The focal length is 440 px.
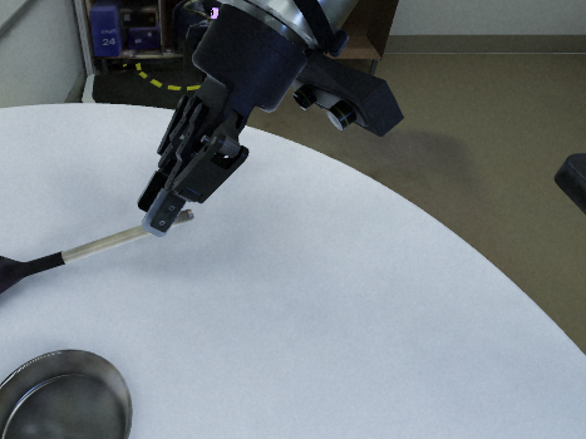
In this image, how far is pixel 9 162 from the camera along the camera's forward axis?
445mm

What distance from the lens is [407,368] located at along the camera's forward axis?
13.88 inches

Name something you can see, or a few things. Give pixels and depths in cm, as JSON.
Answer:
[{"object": "metal bowl", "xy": [29, 418], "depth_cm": 25.9}]

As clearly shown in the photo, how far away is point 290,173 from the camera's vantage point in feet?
1.657

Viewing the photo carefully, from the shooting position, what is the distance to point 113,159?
18.77 inches

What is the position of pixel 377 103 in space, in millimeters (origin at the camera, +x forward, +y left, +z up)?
(321, -49, 79)

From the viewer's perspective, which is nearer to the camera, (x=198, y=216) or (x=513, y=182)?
(x=198, y=216)

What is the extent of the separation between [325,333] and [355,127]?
69.38 inches

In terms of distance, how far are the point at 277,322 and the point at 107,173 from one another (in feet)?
0.839

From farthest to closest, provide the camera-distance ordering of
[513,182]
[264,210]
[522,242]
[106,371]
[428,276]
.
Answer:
[513,182]
[522,242]
[264,210]
[428,276]
[106,371]

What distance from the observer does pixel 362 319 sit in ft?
1.236

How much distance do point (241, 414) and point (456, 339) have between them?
0.581 feet

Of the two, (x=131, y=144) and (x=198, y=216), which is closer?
(x=198, y=216)

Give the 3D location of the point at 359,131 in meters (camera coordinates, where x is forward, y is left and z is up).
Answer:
(2.019, -0.241, 0.384)

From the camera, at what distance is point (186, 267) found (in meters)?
0.381

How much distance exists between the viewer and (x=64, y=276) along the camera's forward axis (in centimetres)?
34.7

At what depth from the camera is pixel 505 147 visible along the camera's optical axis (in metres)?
2.053

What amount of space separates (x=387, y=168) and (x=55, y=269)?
159.3cm
